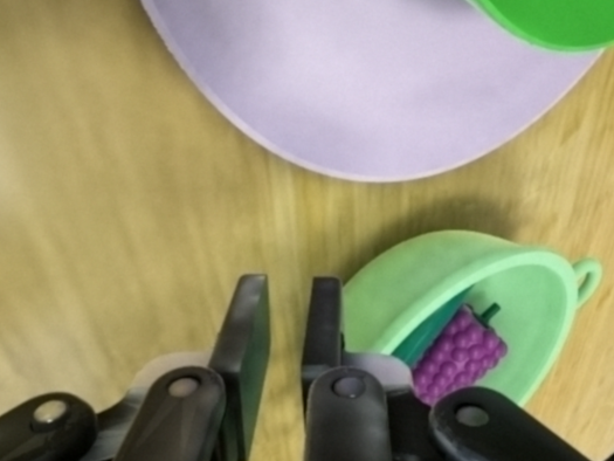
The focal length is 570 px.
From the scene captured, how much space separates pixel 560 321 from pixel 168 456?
0.874ft

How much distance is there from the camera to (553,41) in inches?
5.76

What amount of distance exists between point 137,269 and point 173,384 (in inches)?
4.93

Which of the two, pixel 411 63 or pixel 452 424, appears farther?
pixel 411 63

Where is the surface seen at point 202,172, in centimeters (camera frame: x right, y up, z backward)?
(-3.6, 2.1, -20.1)

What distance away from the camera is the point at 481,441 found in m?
0.079

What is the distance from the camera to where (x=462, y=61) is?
0.757 ft

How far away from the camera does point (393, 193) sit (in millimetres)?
258

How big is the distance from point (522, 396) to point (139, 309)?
21.9cm

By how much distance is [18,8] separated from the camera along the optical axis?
0.482 feet

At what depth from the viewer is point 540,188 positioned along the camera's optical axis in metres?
0.322

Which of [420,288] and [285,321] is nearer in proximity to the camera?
[420,288]

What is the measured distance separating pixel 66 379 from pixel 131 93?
11.4 cm

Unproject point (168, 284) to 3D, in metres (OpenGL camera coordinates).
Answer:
(-0.052, -0.020, -0.221)

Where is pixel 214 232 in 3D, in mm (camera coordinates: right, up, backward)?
(-35, 0, -218)

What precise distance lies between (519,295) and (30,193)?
24.8 cm

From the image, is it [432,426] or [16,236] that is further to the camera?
[16,236]

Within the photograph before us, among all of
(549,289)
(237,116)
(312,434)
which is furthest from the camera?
(549,289)

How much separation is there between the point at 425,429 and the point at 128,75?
5.25 inches

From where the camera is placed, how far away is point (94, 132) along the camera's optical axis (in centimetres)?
17.5

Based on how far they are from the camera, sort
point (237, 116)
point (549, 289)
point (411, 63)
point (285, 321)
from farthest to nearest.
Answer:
1. point (549, 289)
2. point (285, 321)
3. point (411, 63)
4. point (237, 116)

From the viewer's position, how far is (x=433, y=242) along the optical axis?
0.826ft

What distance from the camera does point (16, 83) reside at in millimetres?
157
